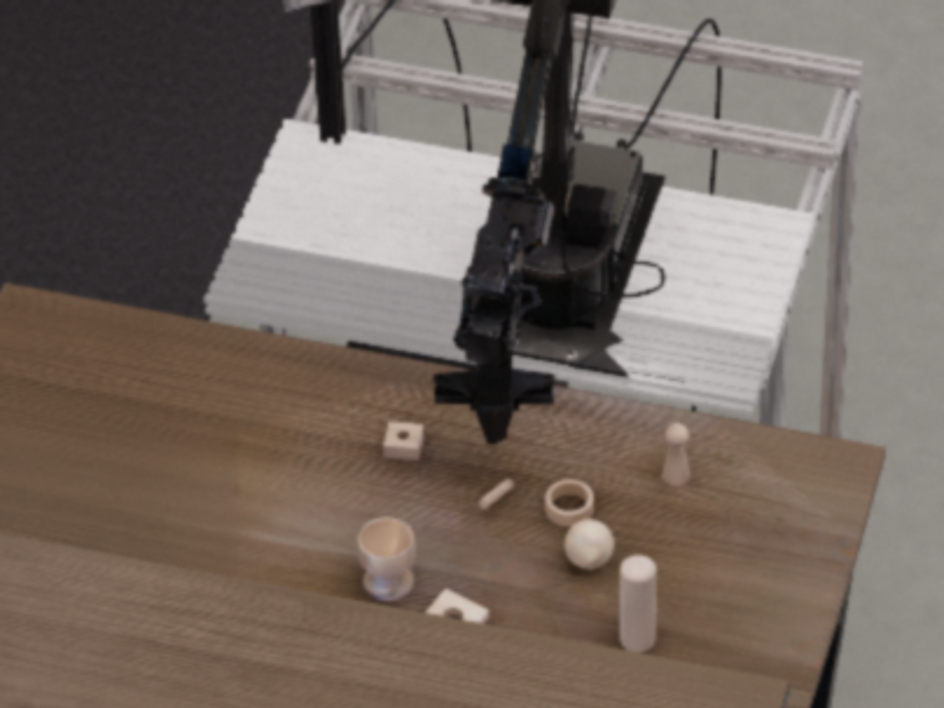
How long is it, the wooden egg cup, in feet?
It's 0.2 ft long.
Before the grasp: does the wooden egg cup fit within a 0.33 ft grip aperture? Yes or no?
Yes
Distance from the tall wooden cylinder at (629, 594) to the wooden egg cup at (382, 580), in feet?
Around 0.7 ft.
